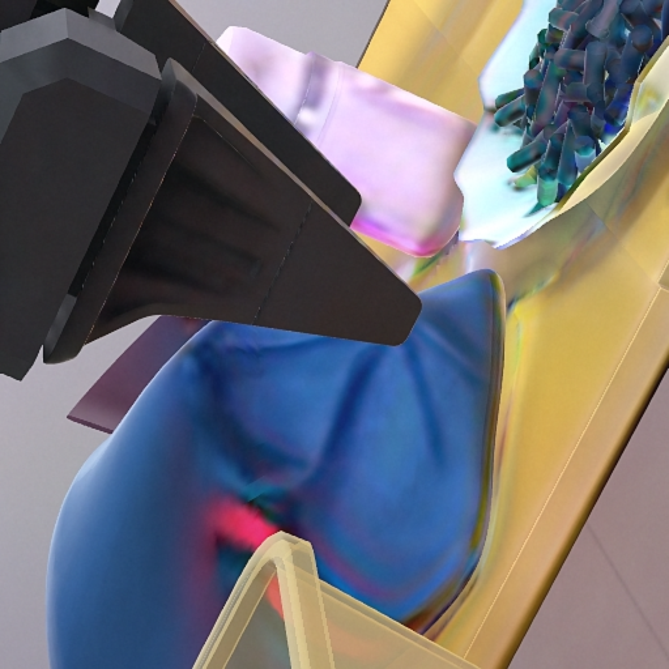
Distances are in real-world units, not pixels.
Q1. The spot at pixel <214, 174> is how far from the spot at pixel <361, 314>? Tell me briefly.
A1. My estimate is 46 mm.

Q2. Which is farther out, the spot at pixel <361, 314> or the spot at pixel <132, 358>? Tell me briefly.
A2. That would be the spot at pixel <132, 358>.

Q3. In three-dimensional space, how far apart are the spot at pixel <299, 289> and the spot at pixel <281, 443>? Tell me briefly.
A3. The distance is about 368 mm.

Q4. what depth is the spot at pixel <299, 289> at
Tell me briefly.
A4. Close to 462 mm.

Q5. I'd like the distance from the camera to the spot at pixel <281, 443>. Tell me briefly.
A5. 827 mm, roughly.

Q6. Find the distance between the spot at pixel <25, 77> and the spot at pixel <553, 211>. Tell me briefly.
A6. Straight line: 420 mm.

Q7. Along the viewing direction, how far away is the spot at pixel <214, 174>? Tell me briefly.
A7. Roughly 445 mm.

Q8. Can you tell if the spot at pixel <25, 77> is more than 710 mm away from the camera? Yes or no?
A8. No

